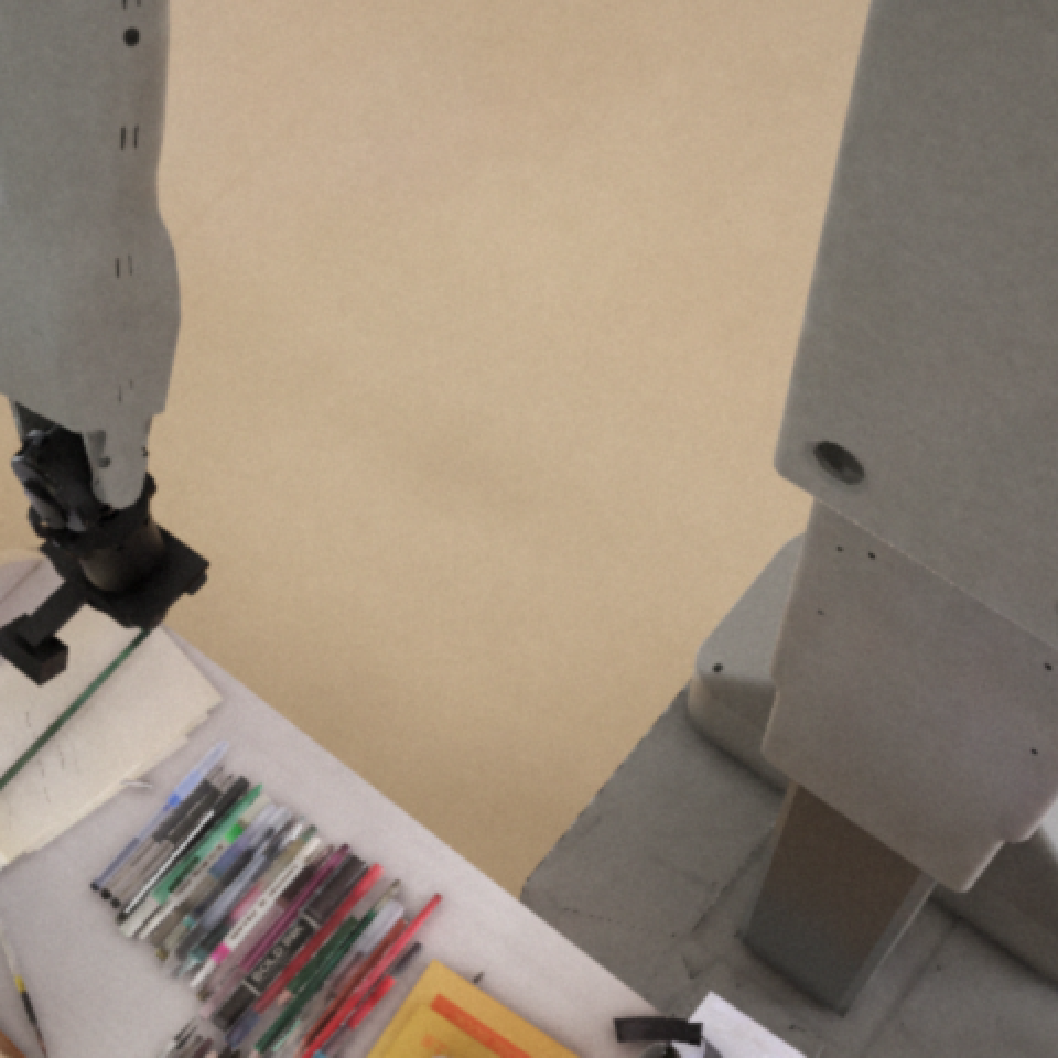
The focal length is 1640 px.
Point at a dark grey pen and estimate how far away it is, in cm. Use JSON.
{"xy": [106, 891], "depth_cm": 113.4}
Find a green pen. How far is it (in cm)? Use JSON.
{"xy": [157, 898], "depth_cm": 112.7}
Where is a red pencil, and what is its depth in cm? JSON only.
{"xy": [366, 986], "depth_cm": 109.0}
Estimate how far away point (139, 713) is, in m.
1.201
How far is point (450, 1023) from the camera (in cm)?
106.6
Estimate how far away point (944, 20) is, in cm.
48.2
